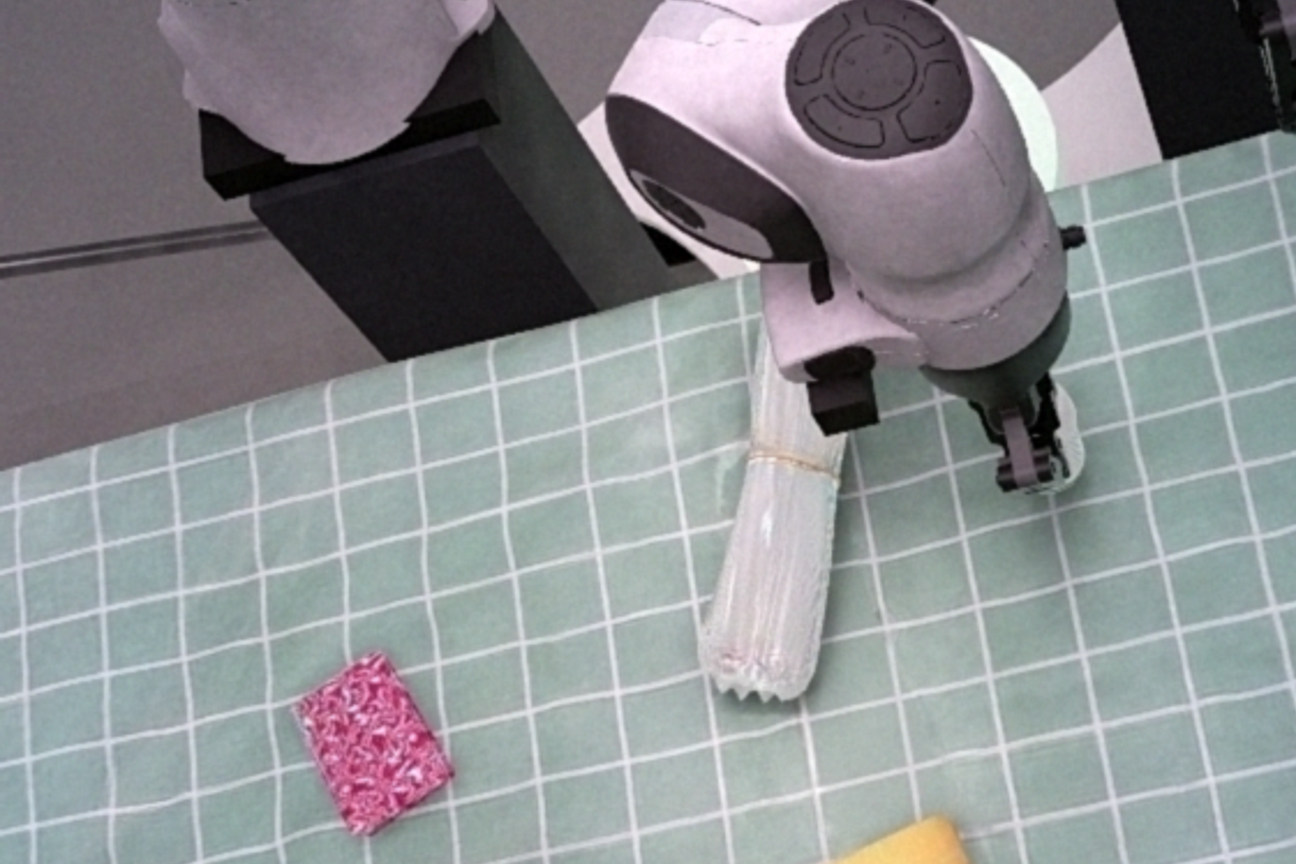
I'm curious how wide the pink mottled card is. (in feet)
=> 0.2 feet.
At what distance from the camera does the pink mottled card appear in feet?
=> 4.8 feet.
